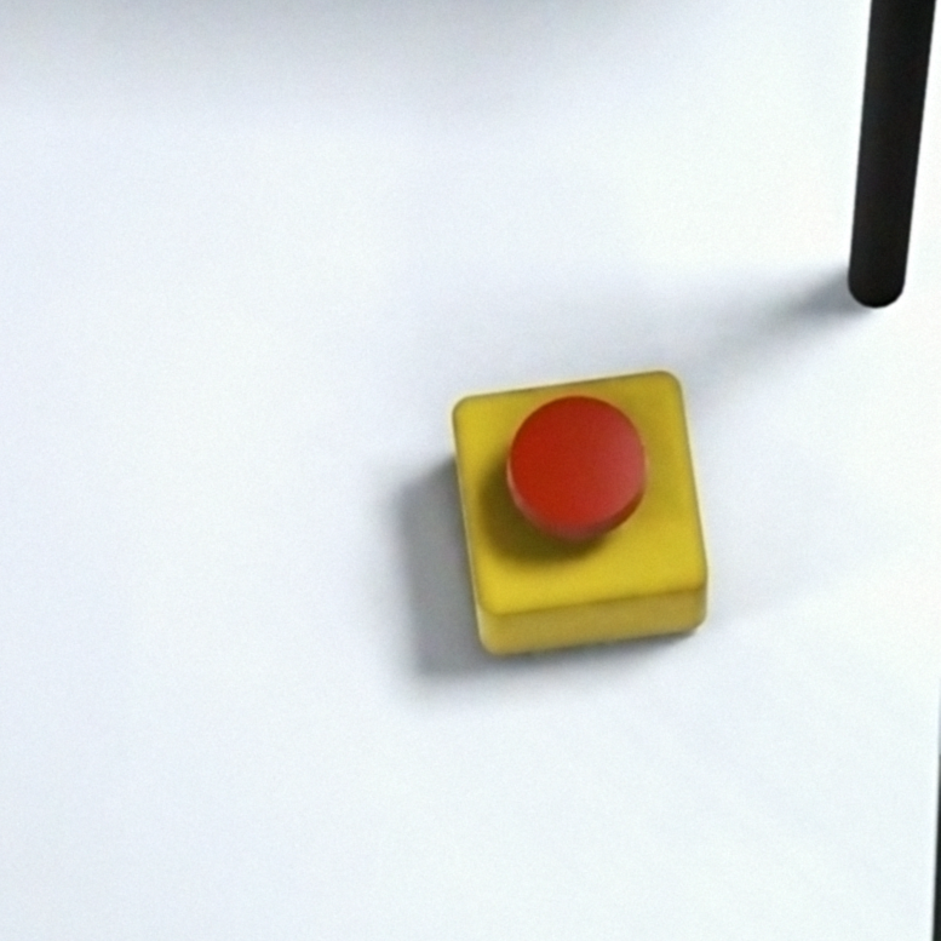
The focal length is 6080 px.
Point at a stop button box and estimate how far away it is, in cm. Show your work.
Location: (623, 477)
Endpoints: (564, 382), (599, 641)
Apparent span = sqrt((599 - 564)^2 + (641 - 382)^2) = 261 px
True span: about 8.1 cm
Depth = focal length * true span / apparent span = 6080 * 8.1 / 261 = 188.7 cm
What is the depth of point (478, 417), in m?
1.830
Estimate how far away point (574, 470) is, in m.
1.791
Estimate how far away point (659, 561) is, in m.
1.813
